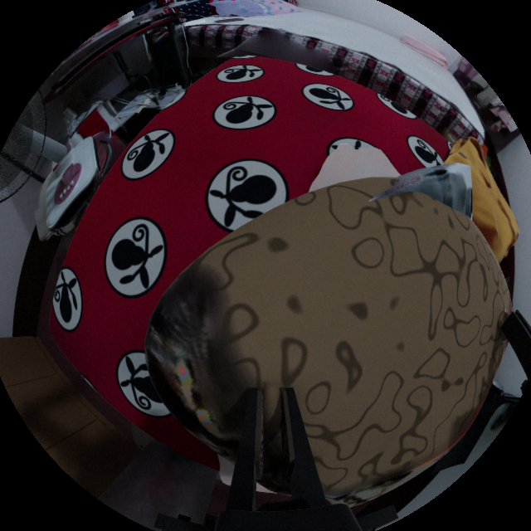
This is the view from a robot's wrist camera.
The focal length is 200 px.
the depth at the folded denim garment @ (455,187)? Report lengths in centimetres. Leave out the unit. 12.2
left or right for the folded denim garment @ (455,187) right
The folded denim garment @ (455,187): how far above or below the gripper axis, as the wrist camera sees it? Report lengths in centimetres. up 15.3
